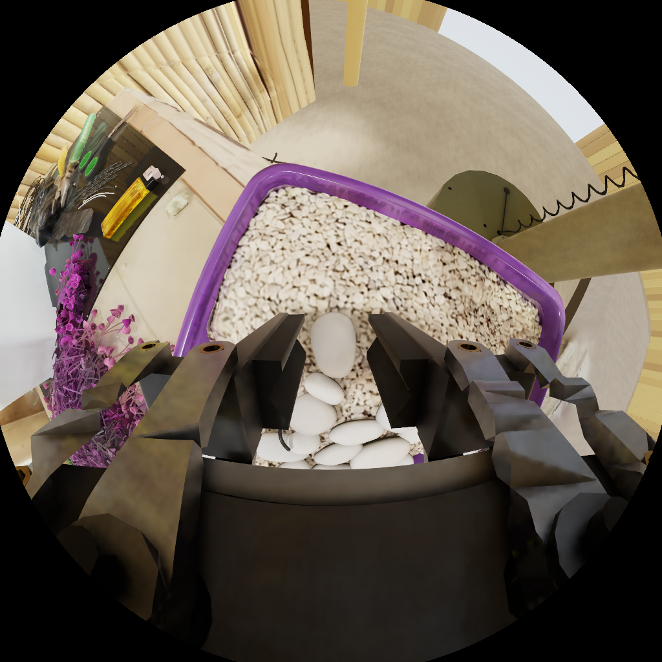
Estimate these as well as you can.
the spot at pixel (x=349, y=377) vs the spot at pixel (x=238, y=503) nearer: The spot at pixel (x=238, y=503).
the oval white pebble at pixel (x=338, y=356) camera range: 10.9 cm.
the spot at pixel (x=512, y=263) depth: 11.2 cm.
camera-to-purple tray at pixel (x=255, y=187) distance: 11.1 cm.
